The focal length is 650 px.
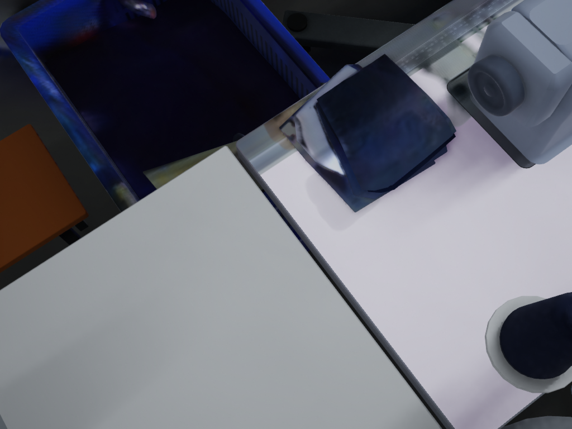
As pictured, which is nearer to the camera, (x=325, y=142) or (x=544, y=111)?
(x=544, y=111)

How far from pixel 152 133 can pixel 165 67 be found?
0.486ft

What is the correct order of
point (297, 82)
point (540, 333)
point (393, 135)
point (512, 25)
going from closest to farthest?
1. point (540, 333)
2. point (512, 25)
3. point (393, 135)
4. point (297, 82)

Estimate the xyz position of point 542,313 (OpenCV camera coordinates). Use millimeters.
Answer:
(204, 78, 519)

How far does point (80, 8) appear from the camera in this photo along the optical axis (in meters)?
1.313

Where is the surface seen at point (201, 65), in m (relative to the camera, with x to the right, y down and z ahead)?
(-0.171, -0.301, 1.313)

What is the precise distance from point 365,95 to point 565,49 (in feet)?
0.991

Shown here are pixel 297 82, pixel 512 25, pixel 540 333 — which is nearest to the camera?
pixel 540 333

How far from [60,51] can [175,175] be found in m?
0.465

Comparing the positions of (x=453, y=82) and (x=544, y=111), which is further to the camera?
(x=453, y=82)

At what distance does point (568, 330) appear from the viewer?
1.632 ft

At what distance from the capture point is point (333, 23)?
1.772 metres

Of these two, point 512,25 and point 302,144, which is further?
point 302,144

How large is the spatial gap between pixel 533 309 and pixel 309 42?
135.4cm

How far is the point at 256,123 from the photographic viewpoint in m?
1.247

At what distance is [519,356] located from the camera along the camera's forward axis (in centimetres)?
56.6

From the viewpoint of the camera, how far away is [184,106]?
129.6cm

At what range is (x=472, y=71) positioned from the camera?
0.802 meters

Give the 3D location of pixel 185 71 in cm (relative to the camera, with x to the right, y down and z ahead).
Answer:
(-20.2, -28.7, 131.3)

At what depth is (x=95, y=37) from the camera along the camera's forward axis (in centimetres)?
138.2

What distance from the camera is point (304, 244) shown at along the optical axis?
159.3 centimetres

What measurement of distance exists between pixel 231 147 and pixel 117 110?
0.308 metres

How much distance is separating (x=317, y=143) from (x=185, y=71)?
458 mm
